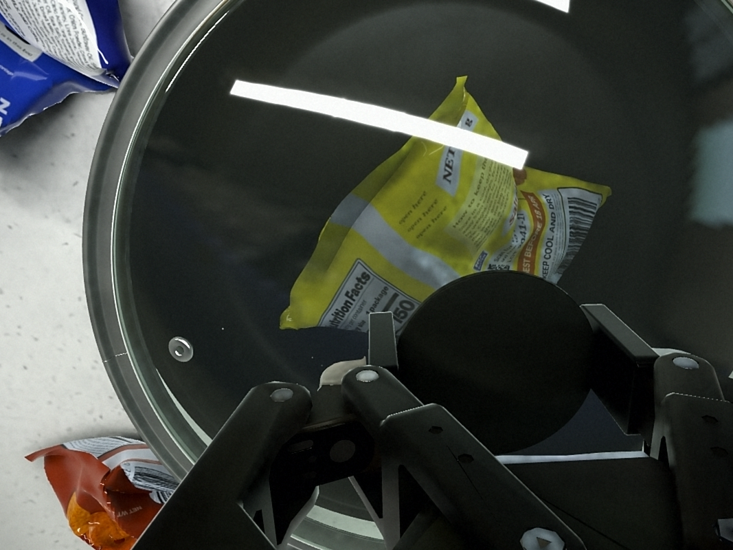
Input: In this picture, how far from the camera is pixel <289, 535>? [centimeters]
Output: 10.9 centimeters.
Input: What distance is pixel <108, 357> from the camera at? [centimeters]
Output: 20.7 centimeters.
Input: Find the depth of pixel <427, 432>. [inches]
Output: 3.6 inches.
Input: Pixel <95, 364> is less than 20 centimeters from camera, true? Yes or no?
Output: No.
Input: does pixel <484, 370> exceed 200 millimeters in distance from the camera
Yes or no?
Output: No.
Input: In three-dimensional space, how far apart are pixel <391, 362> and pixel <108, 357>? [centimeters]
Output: 12.9 centimeters.
